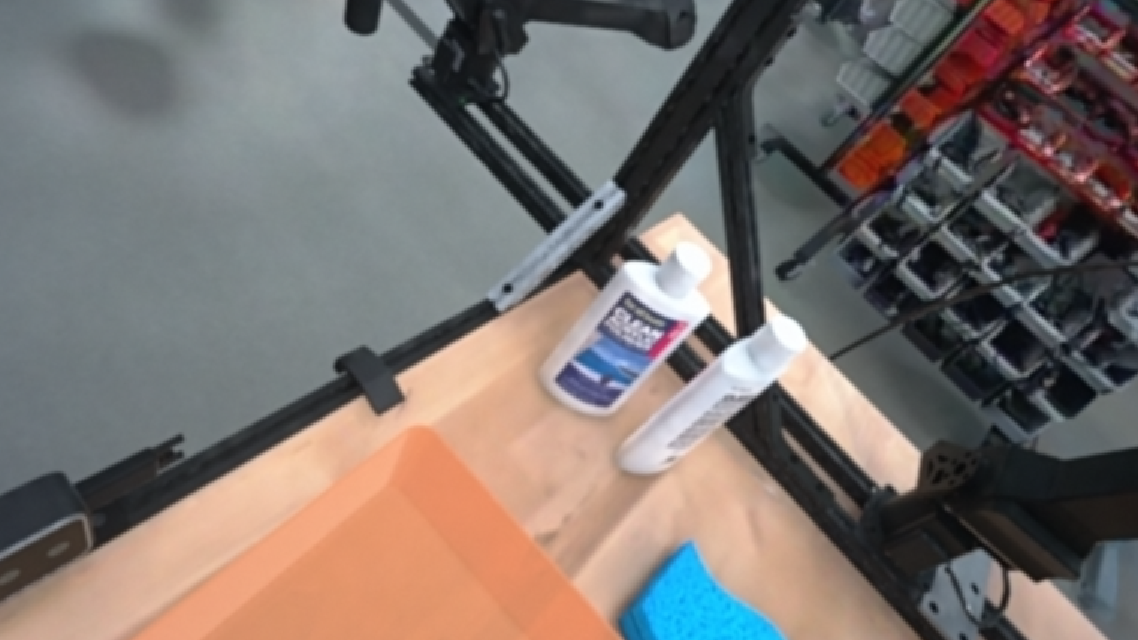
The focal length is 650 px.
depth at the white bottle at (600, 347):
46.6 centimetres.
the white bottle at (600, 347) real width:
6.9 centimetres.
